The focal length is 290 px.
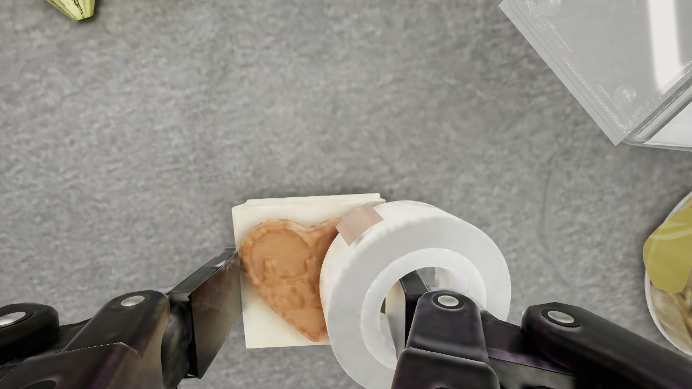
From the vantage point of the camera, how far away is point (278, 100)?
0.408ft

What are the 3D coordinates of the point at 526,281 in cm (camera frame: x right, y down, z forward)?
(8.5, 4.1, 13.9)

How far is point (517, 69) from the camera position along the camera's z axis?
0.13m

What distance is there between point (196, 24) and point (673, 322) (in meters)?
0.25

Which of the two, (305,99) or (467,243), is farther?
(305,99)

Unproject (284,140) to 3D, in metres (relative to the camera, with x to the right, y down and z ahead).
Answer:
(-0.027, -0.024, 0.128)

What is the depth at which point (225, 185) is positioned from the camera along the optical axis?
0.13 meters

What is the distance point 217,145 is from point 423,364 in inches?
4.78

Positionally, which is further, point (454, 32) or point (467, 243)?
point (454, 32)

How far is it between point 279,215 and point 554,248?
0.419ft

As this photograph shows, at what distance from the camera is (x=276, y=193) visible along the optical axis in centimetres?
13.2

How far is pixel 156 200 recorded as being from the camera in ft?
0.43

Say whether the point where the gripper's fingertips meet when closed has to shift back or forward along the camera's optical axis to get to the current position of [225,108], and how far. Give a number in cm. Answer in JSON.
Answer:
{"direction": "forward", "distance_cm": 1.9}

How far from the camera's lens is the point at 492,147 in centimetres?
13.0

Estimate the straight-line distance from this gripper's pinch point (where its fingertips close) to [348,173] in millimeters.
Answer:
46

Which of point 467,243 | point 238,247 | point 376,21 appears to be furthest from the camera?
point 376,21

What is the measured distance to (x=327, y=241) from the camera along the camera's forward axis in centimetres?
9.5

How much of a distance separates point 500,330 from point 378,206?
0.04 m

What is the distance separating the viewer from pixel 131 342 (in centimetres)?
4.6

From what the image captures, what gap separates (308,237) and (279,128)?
0.184 ft

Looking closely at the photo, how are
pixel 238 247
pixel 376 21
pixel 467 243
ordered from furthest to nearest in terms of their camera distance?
pixel 376 21, pixel 238 247, pixel 467 243

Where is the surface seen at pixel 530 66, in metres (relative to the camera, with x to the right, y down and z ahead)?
(0.079, -0.055, 0.126)

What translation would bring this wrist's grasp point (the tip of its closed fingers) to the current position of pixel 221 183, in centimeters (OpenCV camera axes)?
(-4.4, -3.3, 2.4)

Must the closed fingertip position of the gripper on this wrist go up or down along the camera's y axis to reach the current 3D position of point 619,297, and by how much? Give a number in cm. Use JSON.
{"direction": "down", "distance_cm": 2.2}

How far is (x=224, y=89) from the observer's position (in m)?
0.12

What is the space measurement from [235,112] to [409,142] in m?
0.08
